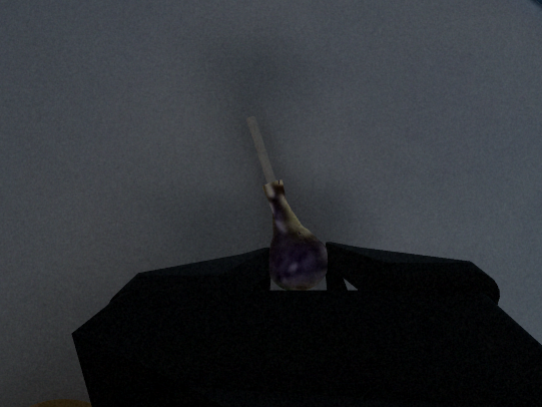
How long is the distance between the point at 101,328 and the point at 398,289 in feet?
0.162

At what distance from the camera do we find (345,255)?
82 millimetres

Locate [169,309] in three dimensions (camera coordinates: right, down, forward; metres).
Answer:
(-0.017, 0.018, 0.047)

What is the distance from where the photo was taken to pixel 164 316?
0.046 meters

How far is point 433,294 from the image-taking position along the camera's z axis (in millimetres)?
45

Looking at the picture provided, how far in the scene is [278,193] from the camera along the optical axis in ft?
0.396

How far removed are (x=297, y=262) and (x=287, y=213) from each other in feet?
0.073

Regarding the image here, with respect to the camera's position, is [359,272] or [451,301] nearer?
[451,301]

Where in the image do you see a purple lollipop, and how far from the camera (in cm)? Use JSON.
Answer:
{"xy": [308, 266], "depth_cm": 11.1}

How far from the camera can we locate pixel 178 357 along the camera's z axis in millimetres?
40

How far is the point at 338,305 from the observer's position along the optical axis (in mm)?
45

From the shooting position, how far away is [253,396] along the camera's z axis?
3.2 cm

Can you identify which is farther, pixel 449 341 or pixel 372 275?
pixel 372 275

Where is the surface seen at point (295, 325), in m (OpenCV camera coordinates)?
(0.004, 0.020, 0.043)

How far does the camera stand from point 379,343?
3.8 cm

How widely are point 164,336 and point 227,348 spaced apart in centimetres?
1.0
